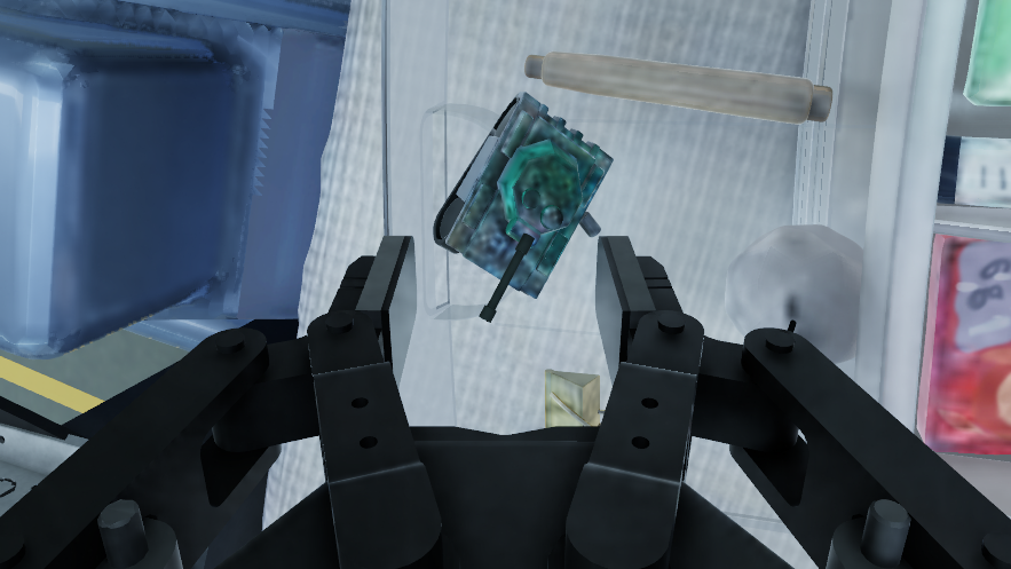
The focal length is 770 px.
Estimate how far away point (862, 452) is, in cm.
11.1
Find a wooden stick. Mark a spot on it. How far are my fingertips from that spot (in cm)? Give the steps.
Where the fingertips would meet: at (506, 279), depth ~ 18.3 cm
Wooden stick: at (729, 89), depth ~ 22.0 cm
Forward = object depth - fingertip depth = 22.0 - 18.3 = 3.7 cm
Right of the fingertips ~ 6.4 cm
Down from the fingertips ~ -5.0 cm
Straight-line distance = sqrt(forward**2 + right**2 + down**2) = sqrt(3.7**2 + 6.4**2 + (-5.0)**2) = 8.9 cm
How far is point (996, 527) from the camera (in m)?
0.10
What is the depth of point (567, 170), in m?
0.22
